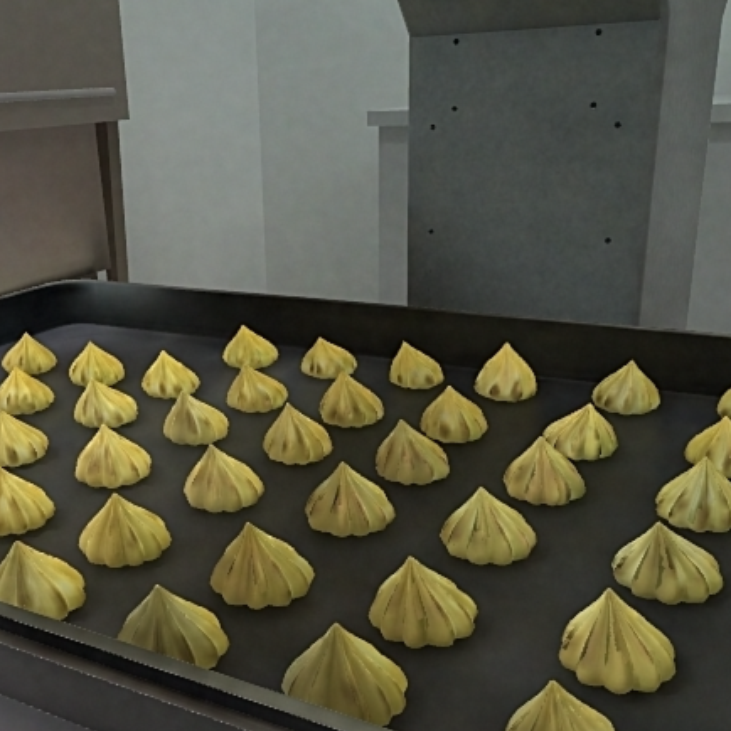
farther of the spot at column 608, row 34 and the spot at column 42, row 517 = The spot at column 608, row 34
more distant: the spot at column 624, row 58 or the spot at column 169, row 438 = The spot at column 624, row 58
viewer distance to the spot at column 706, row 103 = 79 cm
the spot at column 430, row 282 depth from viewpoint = 79 cm
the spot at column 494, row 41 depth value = 73 cm
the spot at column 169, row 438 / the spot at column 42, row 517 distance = 11 cm
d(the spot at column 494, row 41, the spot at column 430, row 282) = 18 cm
